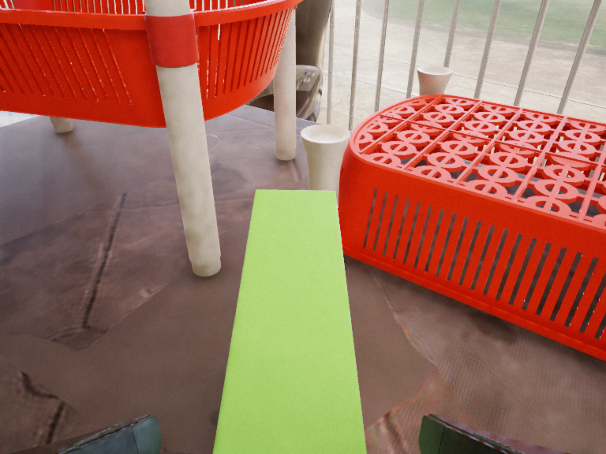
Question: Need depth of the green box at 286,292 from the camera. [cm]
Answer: 15.7 cm

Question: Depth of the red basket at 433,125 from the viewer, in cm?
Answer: 34.3 cm

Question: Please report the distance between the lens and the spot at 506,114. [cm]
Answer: 37.1 cm

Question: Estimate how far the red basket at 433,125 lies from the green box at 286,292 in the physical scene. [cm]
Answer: 23.6 cm

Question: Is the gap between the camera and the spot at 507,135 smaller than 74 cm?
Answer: yes

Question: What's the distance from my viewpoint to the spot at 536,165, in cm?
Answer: 28.7 cm

